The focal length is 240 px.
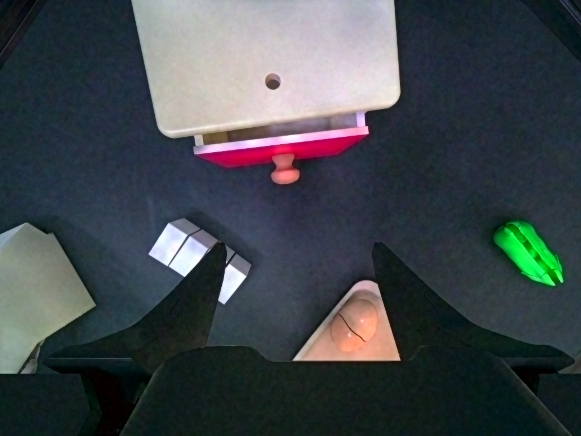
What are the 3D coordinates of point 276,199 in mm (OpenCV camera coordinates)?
(-16, -21, 264)

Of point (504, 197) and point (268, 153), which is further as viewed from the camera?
point (504, 197)

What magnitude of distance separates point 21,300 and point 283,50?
0.294 m

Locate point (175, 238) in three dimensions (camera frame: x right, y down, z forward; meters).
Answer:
(-0.110, 0.020, 0.228)

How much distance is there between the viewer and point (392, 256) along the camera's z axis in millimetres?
124

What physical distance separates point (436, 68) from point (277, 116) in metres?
0.218

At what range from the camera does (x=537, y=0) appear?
0.814ft

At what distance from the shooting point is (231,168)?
0.258m

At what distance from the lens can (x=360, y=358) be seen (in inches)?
11.40

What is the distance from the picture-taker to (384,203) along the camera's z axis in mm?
269

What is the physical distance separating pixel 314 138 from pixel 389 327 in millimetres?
247

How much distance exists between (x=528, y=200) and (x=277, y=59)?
0.321 meters

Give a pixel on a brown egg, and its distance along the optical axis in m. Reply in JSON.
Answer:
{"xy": [363, 322], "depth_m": 0.240}

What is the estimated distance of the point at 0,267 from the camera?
0.666ft

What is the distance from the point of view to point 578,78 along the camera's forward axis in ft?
0.848

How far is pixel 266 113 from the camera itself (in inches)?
5.65

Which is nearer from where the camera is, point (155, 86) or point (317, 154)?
point (155, 86)

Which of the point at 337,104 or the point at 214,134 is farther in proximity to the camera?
the point at 214,134
